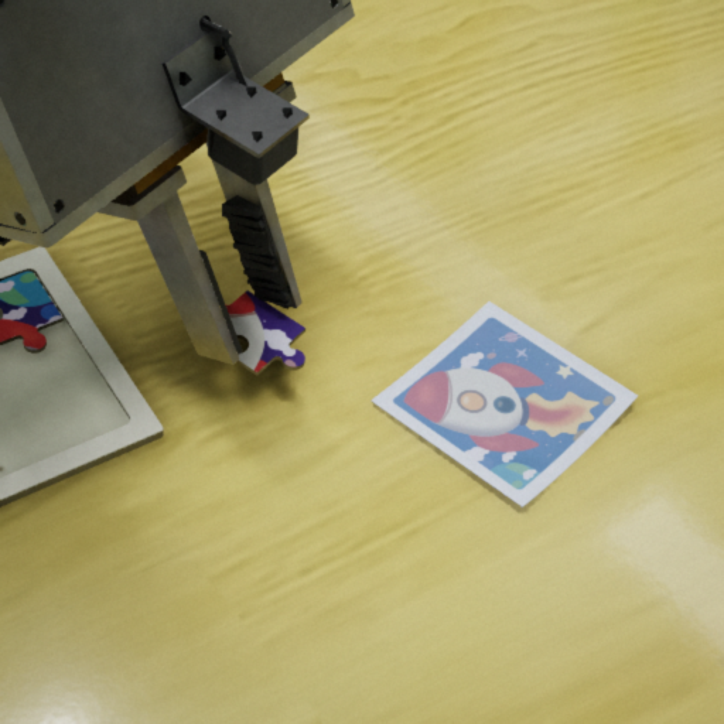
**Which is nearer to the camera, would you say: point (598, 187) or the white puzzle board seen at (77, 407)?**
white puzzle board seen at (77, 407)

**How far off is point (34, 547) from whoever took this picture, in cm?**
57.1

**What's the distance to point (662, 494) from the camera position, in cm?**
60.9

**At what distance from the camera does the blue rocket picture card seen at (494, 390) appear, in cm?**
63.4

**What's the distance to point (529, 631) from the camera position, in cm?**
56.6

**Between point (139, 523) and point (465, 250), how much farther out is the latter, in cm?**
10.3

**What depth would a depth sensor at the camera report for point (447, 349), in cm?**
64.6

